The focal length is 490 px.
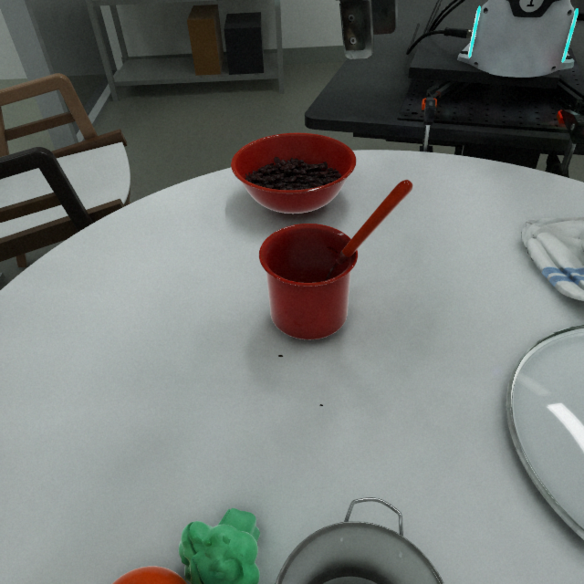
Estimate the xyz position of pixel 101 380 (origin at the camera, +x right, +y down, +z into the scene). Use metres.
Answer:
(-0.177, 0.082, 0.457)

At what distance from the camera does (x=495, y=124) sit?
76.7cm

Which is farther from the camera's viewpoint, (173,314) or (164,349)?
(173,314)

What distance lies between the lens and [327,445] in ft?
1.310

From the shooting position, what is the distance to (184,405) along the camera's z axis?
17.03 inches

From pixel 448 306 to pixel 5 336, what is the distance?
0.459m

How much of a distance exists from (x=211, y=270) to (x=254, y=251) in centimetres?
5.9

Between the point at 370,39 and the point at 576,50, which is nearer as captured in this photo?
the point at 370,39

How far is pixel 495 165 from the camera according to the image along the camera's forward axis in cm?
72.6

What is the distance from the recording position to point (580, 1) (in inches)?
53.00

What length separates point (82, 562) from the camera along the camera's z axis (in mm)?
340

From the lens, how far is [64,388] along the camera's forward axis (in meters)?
0.451

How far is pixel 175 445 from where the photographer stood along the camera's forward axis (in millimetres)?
404

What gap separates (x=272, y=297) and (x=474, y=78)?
24.03 inches

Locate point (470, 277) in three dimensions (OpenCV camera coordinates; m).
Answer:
(0.198, -0.016, 0.544)

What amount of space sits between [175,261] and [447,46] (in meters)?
0.696

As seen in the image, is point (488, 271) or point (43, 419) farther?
point (488, 271)
